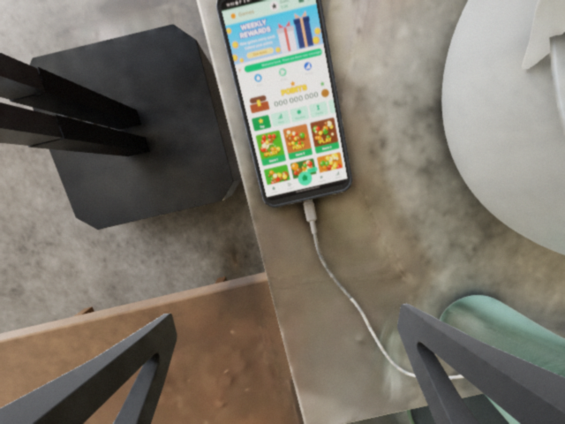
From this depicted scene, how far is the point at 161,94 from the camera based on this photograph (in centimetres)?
82.0

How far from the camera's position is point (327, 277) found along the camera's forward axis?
0.758ft

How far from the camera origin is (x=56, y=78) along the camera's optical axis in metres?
0.520

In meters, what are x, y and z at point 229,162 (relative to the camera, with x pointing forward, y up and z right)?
(0.895, 0.188, -0.198)

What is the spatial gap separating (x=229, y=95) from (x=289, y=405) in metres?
0.505

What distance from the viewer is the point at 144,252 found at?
116.8 centimetres

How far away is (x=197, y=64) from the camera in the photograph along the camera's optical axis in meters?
0.807

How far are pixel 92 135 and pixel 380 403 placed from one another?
2.542 ft

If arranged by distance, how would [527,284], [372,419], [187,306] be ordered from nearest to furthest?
[527,284] < [187,306] < [372,419]

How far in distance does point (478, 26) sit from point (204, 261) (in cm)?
121.1

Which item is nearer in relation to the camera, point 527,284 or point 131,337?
point 131,337

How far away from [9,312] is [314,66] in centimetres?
184.6

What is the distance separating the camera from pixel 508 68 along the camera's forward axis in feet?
0.388

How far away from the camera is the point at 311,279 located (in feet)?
0.758

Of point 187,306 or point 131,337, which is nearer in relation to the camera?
point 131,337

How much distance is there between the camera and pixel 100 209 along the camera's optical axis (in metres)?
0.882

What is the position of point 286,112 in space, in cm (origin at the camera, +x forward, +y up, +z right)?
(19.3, 8.1, 0.3)
